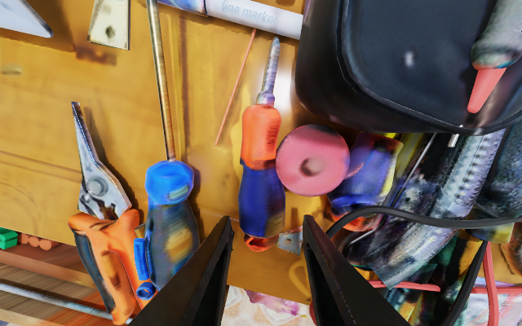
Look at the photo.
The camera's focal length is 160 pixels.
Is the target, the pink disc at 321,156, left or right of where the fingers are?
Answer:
Going by the photo, right.
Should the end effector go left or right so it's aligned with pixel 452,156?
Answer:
I'd say right.
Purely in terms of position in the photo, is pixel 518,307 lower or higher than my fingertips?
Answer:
Pixel 518,307 is lower in the photo.
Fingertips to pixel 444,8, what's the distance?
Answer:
Around 4.4 inches to pixel 444,8.
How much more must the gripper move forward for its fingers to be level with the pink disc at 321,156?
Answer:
About 0.8 inches.
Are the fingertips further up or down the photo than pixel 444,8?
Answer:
In the photo, the fingertips appear further down.
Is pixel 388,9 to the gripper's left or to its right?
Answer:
I'm going with right.
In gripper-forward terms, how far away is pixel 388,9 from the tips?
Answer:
Roughly 0.3 inches.
